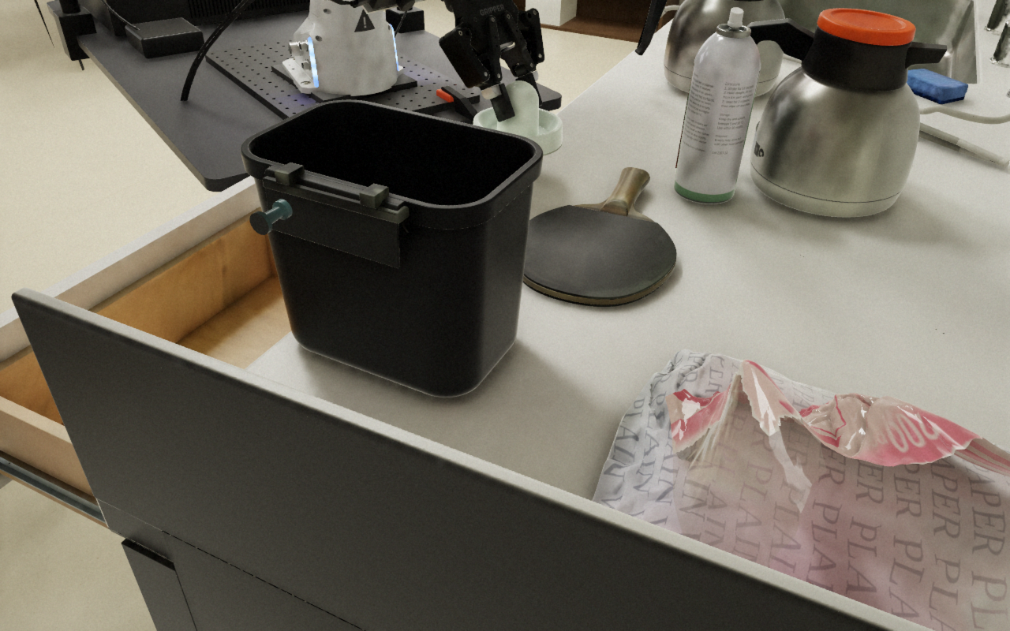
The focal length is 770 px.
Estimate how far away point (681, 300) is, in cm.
68.3
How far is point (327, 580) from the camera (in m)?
0.407
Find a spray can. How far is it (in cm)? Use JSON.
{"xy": [720, 163], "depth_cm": 80.5}
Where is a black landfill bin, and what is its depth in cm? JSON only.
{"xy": [405, 241], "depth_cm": 49.0}
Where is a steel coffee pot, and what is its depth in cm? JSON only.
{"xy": [864, 143], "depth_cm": 76.4}
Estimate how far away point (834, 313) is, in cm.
67.1
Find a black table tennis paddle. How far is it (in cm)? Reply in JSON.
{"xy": [583, 241], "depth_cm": 73.7}
